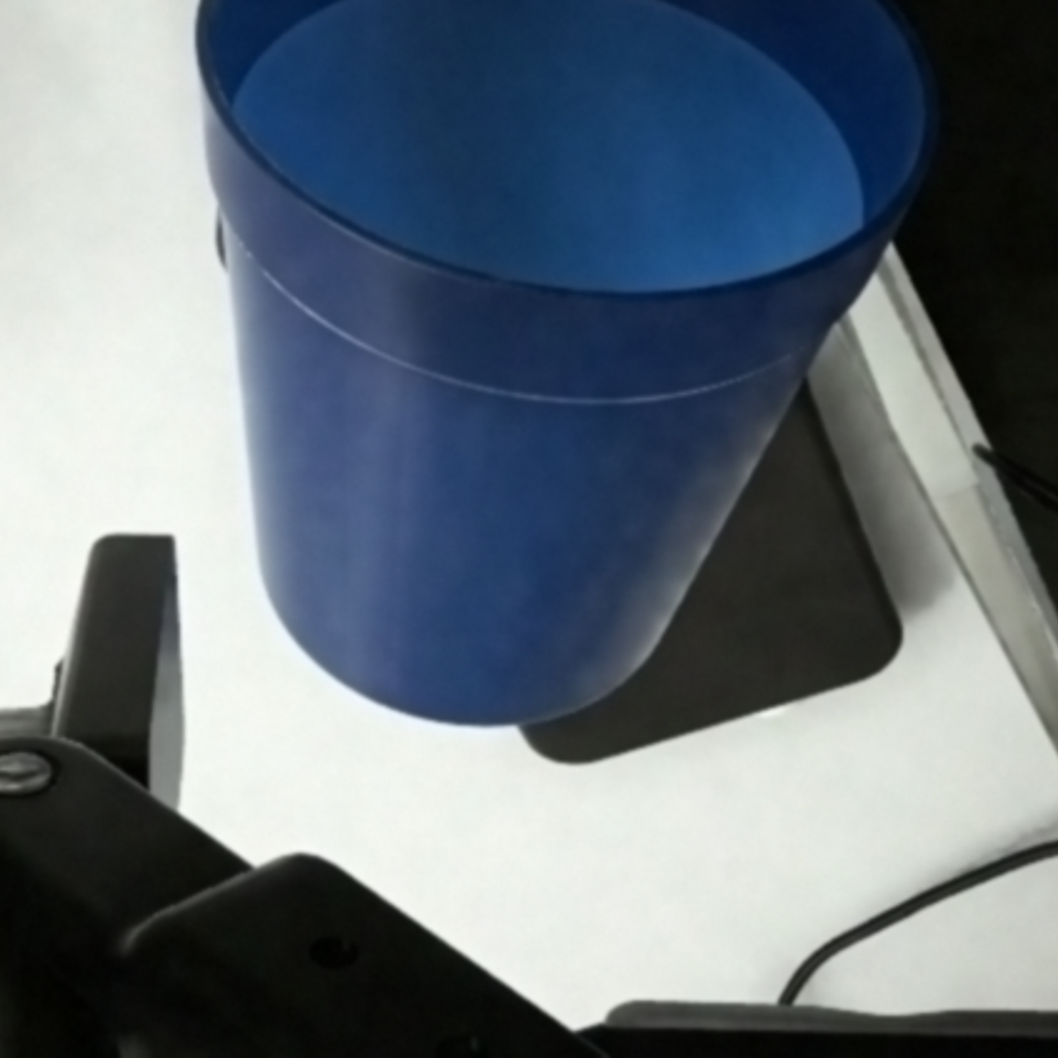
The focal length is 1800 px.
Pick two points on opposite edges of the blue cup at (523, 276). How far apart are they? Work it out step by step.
Actual size ≈ 6.8 cm
Edges: (200, 88), (777, 425)
Size in the image = √((777 - 200)² + (425 - 88)²) = 668 px
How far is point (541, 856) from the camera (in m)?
0.358
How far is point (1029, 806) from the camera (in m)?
0.350
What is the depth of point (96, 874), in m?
0.101
